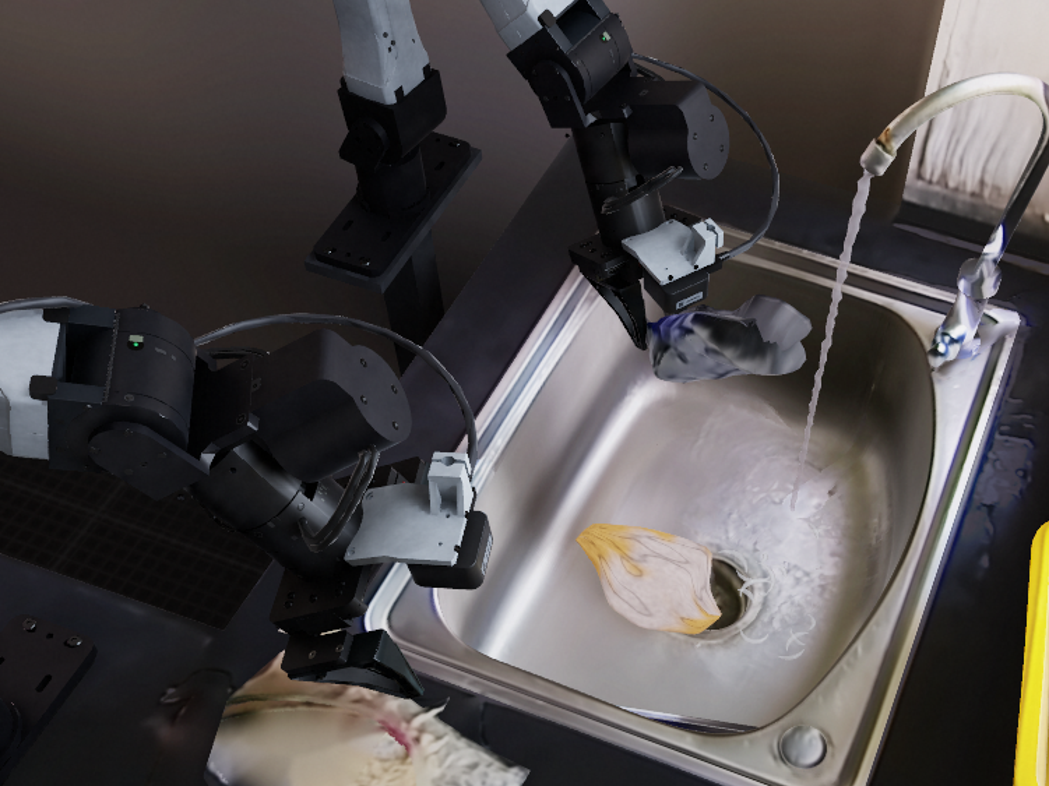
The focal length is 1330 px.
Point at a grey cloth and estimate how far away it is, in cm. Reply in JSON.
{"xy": [710, 339], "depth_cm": 105.4}
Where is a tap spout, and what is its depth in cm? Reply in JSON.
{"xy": [883, 151], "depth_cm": 98.7}
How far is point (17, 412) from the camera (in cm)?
63.6
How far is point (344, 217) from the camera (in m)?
1.263
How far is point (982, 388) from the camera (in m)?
1.199
